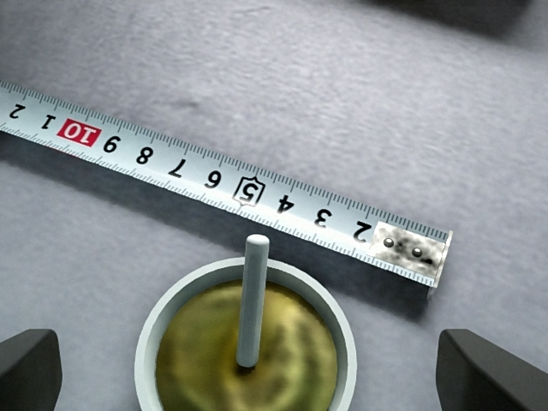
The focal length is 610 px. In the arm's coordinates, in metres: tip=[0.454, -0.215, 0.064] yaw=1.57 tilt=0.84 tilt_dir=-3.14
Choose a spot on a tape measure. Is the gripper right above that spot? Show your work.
Tape measure: at (226, 193)
Going straight down, the gripper lands at: (253, 392)
Offset right in the picture ≈ -0.008 m
Offset up in the picture ≈ 0.053 m
Picture right, in the arm's axes = (cos(yaw), sin(yaw)) = (cos(1.57), sin(1.57)) = (0.001, 1.000)
Picture up, in the arm's axes = (-sin(yaw), cos(yaw)) = (-1.000, 0.001)
Move = offset right * picture right + offset up * picture up = -0.008 * (0.001, 1.000) + 0.053 * (-1.000, 0.001) = (-0.053, -0.008) m
New position = tip + move = (0.454, -0.215) + (-0.053, -0.008) = (0.401, -0.223) m
Distance to move = sqrt((-0.053)^2 + (-0.008)^2) = 0.054 m
Lined up (within 0.02 m)? 0.054 >= 0.02, so no
